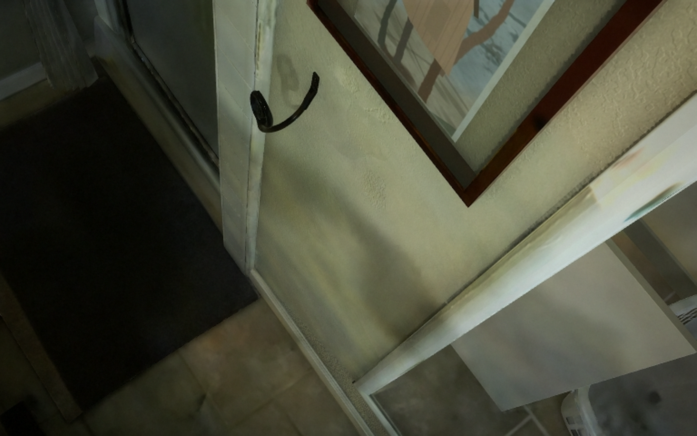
Input: Depth of the bath mat @ [68, 216] from the viewer? No need to be exact.
Output: 2.1m
Input: i need the depth for the black wall hook @ [261, 120]
No need to be exact.
Output: 0.9m
Input: Let me know the depth of the spot at pixel [38, 300]. No need to be exact.
Output: 2.0m
Input: which one is more distant the spot at pixel [408, 435] or the spot at pixel [69, 356]
Output: The spot at pixel [69, 356]
Input: Say how far the black wall hook @ [261, 120] is from the bath mat @ [68, 216]. No need to be exact.
Output: 1.4m
